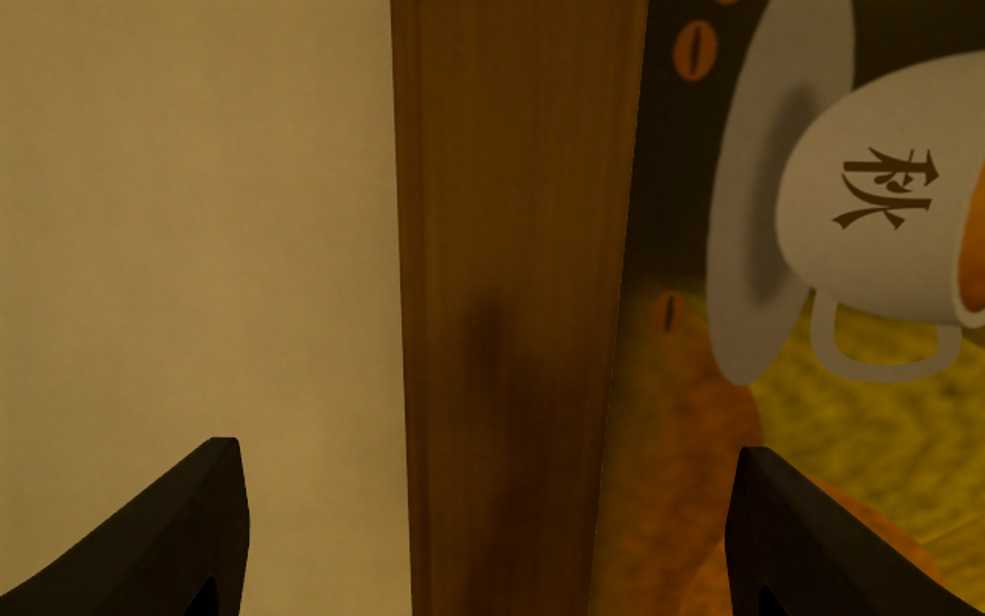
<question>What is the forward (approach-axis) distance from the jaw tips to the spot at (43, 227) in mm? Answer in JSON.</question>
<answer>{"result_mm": 66}</answer>
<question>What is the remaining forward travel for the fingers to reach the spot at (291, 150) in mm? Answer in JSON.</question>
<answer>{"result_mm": 61}</answer>
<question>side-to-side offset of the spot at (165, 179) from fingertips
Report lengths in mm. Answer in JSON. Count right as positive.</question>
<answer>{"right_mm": -51}</answer>
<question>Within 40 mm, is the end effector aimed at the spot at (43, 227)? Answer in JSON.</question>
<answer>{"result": false}</answer>
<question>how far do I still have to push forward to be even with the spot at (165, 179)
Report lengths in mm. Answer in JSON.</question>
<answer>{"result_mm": 63}</answer>
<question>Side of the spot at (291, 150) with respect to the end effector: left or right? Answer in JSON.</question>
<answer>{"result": "left"}</answer>
